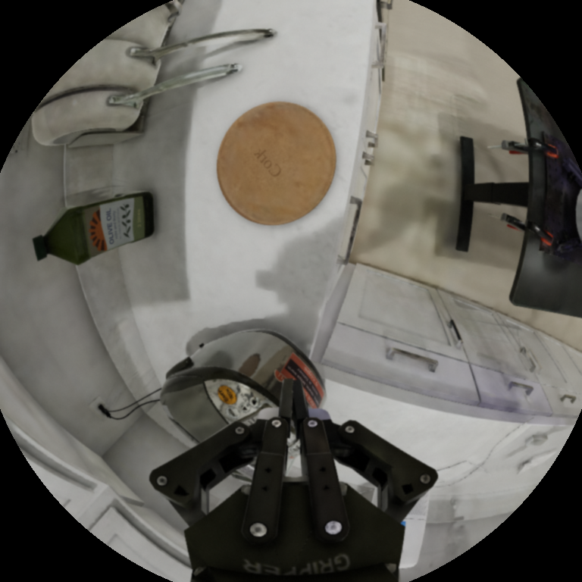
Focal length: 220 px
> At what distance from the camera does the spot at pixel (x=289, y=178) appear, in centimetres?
26 centimetres
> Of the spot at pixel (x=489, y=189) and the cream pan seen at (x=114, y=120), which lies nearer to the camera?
The cream pan seen at (x=114, y=120)
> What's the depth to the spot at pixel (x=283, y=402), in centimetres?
12 centimetres
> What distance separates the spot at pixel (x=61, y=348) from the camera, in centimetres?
38 centimetres
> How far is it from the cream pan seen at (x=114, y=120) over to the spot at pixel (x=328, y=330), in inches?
28 inches
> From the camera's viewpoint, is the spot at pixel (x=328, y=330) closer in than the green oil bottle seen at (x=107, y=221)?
No
